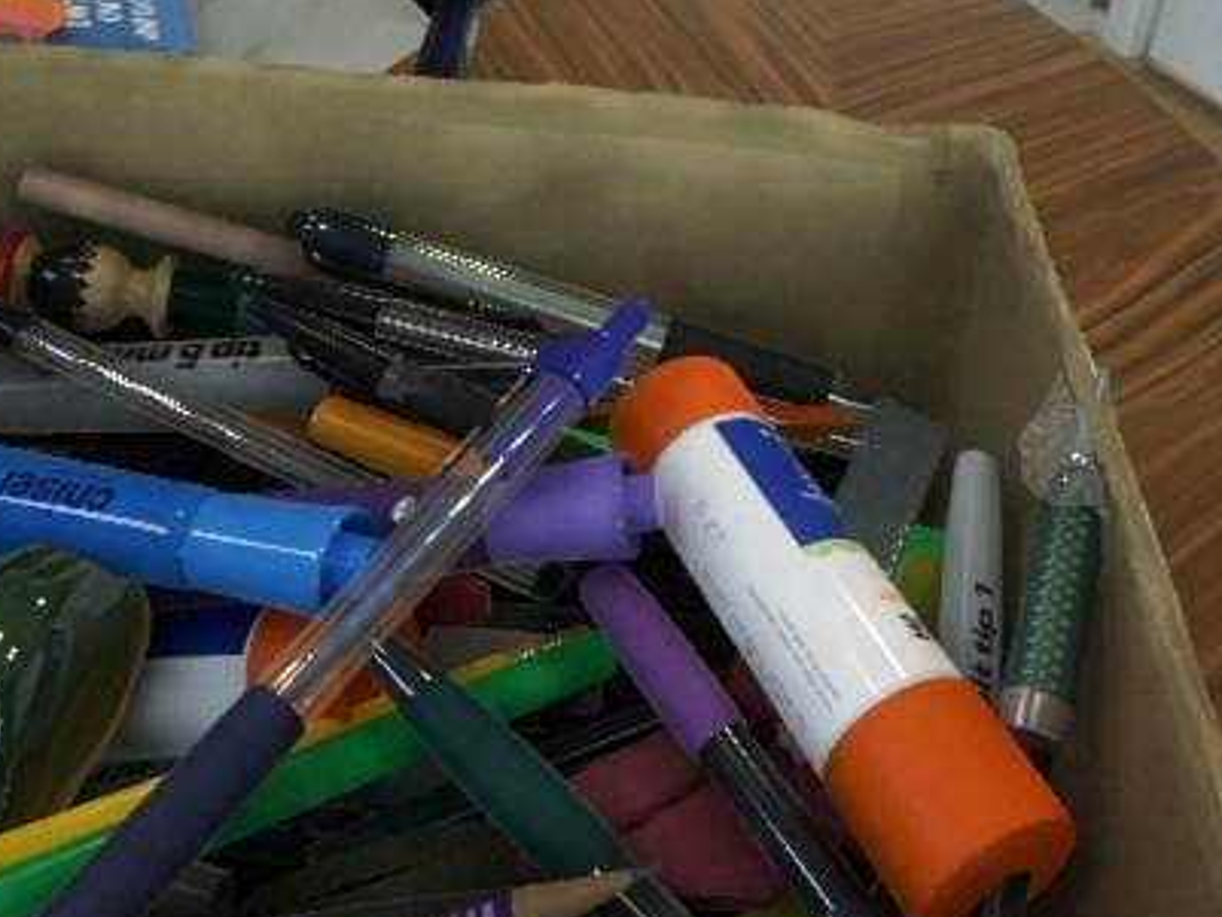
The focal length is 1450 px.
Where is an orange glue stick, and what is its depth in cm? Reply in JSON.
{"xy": [799, 571], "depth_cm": 22.4}
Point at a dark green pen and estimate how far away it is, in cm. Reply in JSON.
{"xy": [528, 790], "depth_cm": 20.4}
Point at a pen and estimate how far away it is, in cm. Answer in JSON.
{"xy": [159, 824], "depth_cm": 18.1}
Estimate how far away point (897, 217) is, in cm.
30.5
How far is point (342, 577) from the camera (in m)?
0.213
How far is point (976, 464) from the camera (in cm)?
26.8
